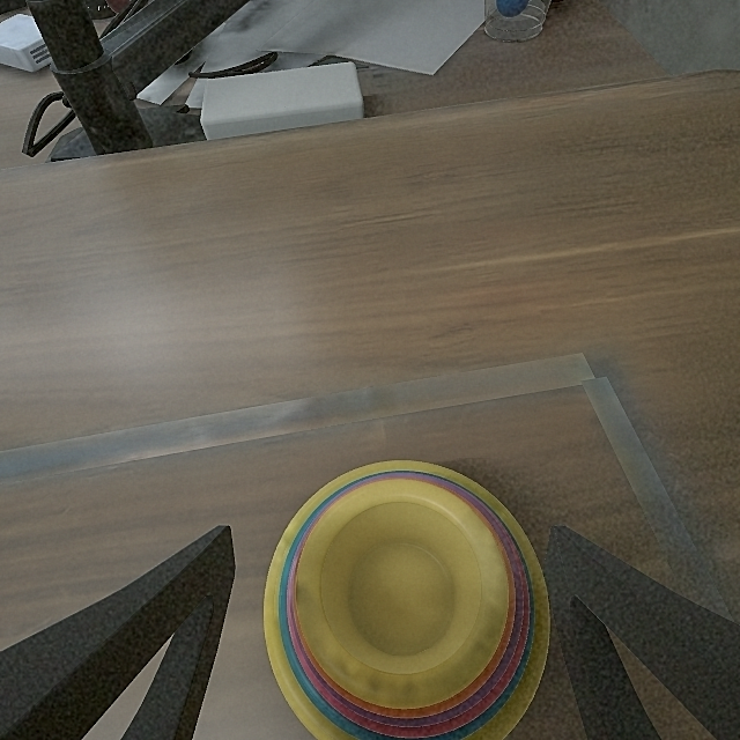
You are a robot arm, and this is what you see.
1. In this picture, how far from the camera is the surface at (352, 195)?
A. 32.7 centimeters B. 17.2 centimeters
A. 32.7 centimeters
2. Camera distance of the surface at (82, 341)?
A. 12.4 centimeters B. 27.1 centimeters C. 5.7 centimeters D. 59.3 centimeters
B. 27.1 centimeters
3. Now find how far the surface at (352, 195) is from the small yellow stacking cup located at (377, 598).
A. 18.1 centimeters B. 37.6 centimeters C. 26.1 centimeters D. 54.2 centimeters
C. 26.1 centimeters
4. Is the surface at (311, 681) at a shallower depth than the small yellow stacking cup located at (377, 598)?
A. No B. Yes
B. Yes
